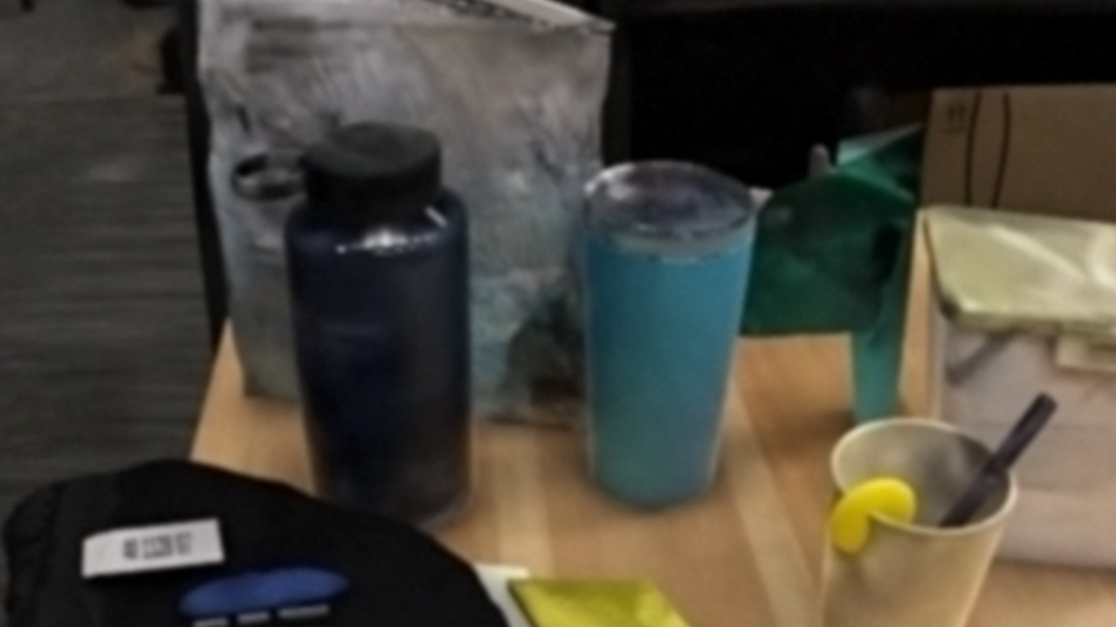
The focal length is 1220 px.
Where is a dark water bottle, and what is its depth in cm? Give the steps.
Pixel: (398, 326)
Opposite edges: (294, 362), (472, 358)
Apparent size = √((472 − 294)² + (362 − 358)²) = 178 px
Physical size ≈ 8.9 cm
Distance = focal length × physical size ÷ apparent size = 1220 × 8.9 ÷ 178 = 61.0 cm
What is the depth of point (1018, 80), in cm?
173.0
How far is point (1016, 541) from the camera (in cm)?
61.6
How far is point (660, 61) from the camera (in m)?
1.666
